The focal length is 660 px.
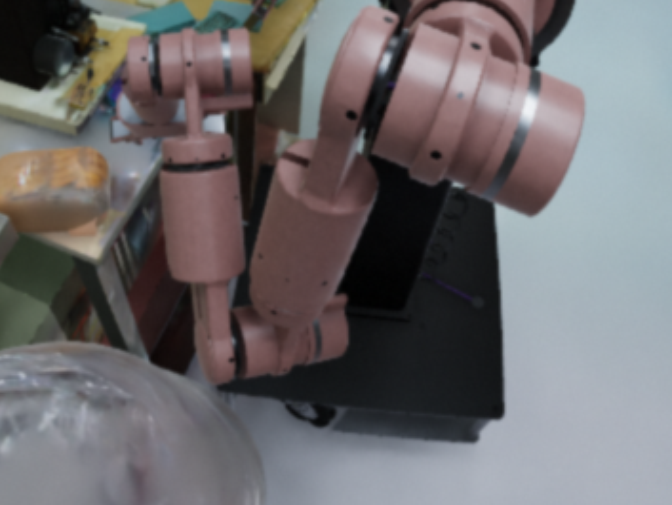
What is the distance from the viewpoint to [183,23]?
1.127 meters

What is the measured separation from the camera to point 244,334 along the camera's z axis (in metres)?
0.566

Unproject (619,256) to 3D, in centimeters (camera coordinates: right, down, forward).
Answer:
(86.9, 3.6, 189.5)

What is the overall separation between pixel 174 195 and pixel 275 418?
1.125m

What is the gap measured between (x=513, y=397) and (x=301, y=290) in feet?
4.224

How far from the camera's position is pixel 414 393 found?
1.271 m

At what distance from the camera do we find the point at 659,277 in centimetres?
186.6

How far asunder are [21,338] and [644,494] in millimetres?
1494

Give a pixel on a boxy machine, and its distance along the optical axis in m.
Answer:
(42, 42), 0.891 m

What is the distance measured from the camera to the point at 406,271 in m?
1.218

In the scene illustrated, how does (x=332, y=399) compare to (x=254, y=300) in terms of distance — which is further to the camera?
(x=332, y=399)

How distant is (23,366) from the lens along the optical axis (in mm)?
689

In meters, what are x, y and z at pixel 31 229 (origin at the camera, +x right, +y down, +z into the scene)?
(-0.428, -0.023, 0.857)

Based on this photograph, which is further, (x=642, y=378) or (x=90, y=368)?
(x=642, y=378)

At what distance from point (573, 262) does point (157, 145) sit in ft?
4.387

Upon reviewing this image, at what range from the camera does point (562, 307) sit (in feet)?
5.857

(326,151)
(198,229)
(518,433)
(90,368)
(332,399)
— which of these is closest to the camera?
(326,151)

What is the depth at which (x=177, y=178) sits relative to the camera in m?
0.511
